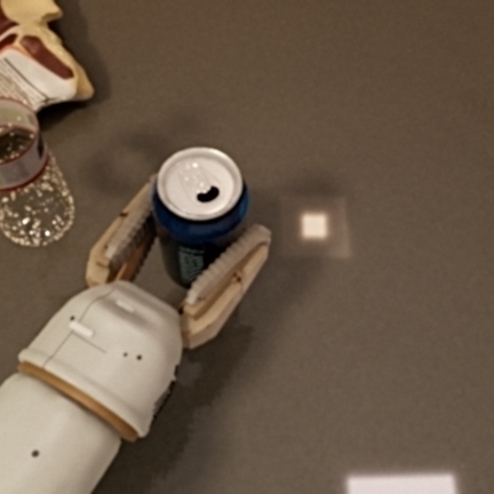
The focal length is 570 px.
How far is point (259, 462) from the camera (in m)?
0.46
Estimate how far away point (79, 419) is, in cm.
31.6
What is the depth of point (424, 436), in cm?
48.4
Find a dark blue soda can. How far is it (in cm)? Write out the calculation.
Position in the image: (194, 238)
Edge pixels: (155, 225), (248, 208)
Size in pixels = √((248 - 155)² + (225 - 208)²) = 95 px
Physical size ≈ 6.4 cm
Depth = focal length · physical size / size in pixels = 570 · 6.4 / 95 = 38.4 cm
